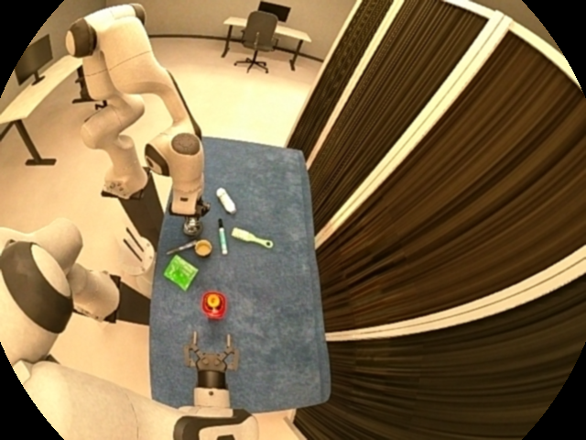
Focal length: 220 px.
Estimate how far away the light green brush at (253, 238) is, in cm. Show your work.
Real size ≈ 16.7 cm
Edge pixels: (232, 231), (272, 246)
Apparent size = √((272 − 232)² + (246 − 231)²) = 43 px
Distance = focal length × real size ÷ apparent size = 220 × 16.7 ÷ 43 = 85.4 cm
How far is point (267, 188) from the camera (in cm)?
99.3
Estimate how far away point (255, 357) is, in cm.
62.6
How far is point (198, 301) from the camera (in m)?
0.662
